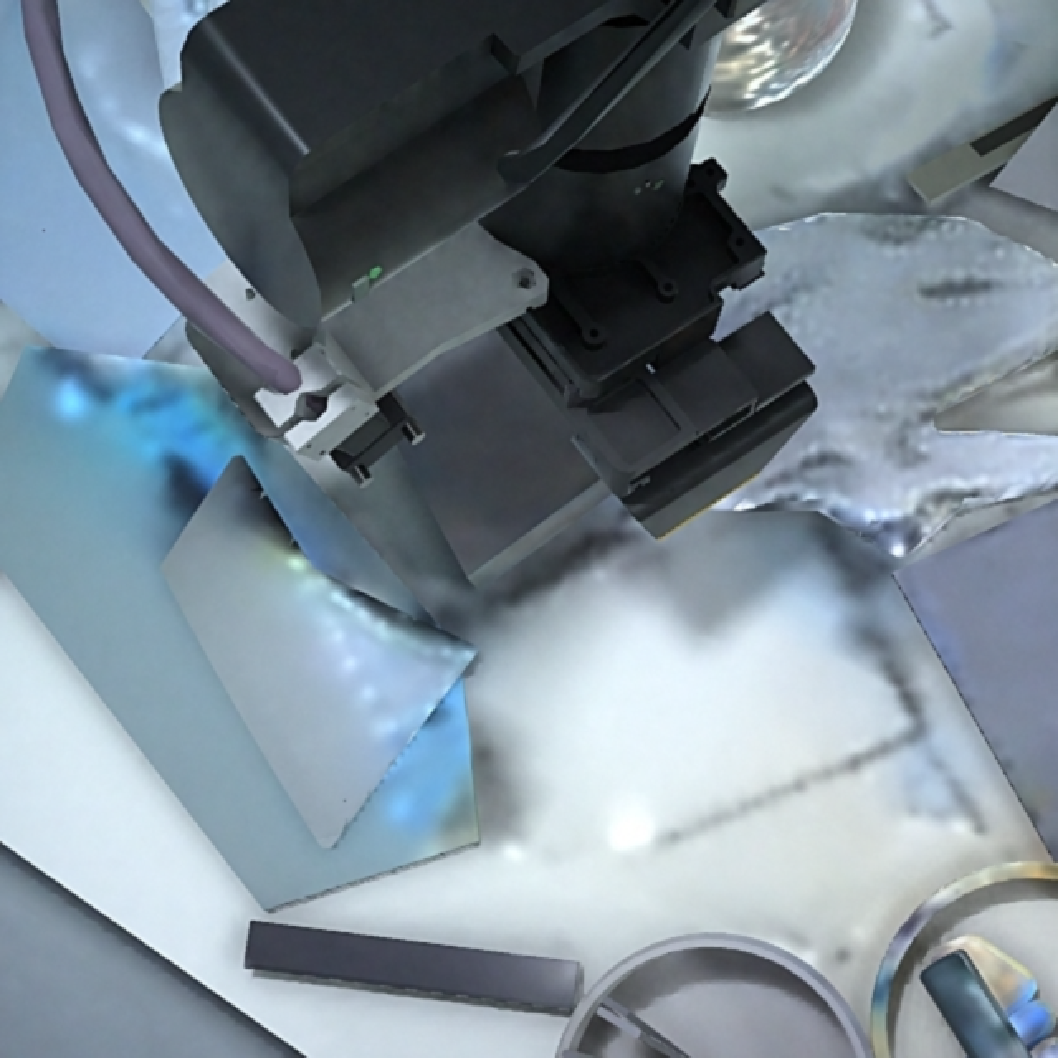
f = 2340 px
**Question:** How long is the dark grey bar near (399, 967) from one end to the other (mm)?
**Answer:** 98 mm

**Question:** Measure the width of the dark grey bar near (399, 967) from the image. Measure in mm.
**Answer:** 14 mm

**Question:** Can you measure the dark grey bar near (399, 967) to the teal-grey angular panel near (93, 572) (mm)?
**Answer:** 154 mm

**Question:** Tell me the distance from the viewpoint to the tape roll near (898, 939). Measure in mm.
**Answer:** 652 mm

